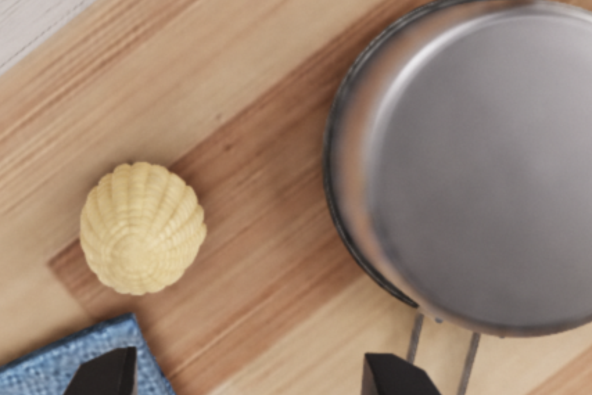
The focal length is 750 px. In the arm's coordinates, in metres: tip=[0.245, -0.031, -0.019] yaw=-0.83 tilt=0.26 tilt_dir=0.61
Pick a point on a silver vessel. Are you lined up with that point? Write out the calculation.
Silver vessel: pixel (530, 153)
Going straight down, the gripper lands at: (231, 294)
Gap right in the picture ≈ 0.074 m
Gap up in the picture ≈ 0.046 m
Picture right, in the arm's axes = (cos(yaw), sin(yaw)) = (cos(-0.83), sin(-0.83)) = (0.675, -0.738)
Picture up, in the arm's axes = (-sin(yaw), cos(yaw)) = (0.738, 0.675)
Move = gap right × picture right + gap up × picture up = 0.074 × (0.675, -0.738) + 0.046 × (0.738, 0.675) = (0.084, -0.024) m
New position = tip + move = (0.245, -0.031) + (0.084, -0.024) = (0.329, -0.055) m
Length of the move = √(0.084² + (-0.024)²) = 0.087 m
Lined up (within 0.02 m)? 0.087 ≥ 0.02, so no
